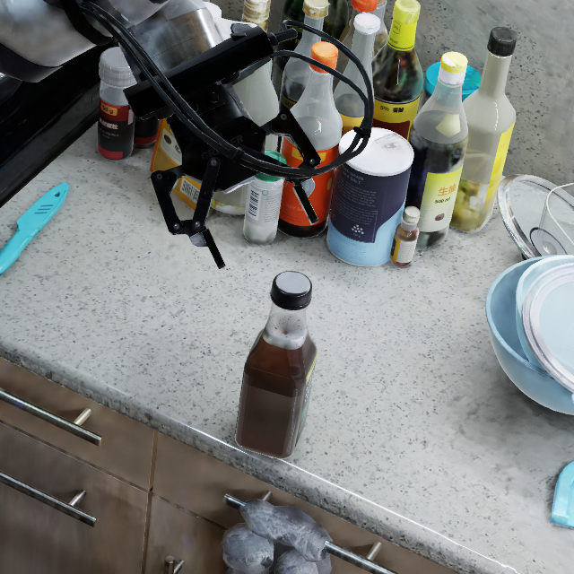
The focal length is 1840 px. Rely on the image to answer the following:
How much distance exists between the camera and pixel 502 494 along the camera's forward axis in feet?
6.257

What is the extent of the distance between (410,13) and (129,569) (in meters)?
0.730

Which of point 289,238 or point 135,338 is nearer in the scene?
point 135,338

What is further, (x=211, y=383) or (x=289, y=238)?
(x=289, y=238)

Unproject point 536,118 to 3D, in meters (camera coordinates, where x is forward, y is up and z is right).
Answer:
(2.247, 0.206, 0.306)

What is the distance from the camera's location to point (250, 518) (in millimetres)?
1942

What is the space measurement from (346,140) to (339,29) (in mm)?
218

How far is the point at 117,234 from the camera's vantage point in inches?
84.61

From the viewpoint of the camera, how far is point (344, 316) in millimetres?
2087

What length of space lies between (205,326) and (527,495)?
1.335ft

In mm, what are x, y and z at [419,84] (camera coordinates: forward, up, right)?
(2156, 237, 155)

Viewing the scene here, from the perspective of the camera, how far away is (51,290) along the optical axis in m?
2.064

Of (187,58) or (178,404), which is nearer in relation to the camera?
(187,58)

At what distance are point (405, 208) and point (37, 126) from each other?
45.2cm

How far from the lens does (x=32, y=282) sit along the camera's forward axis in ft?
6.790

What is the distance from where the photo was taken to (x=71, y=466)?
2.117 m

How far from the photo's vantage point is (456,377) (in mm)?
2032
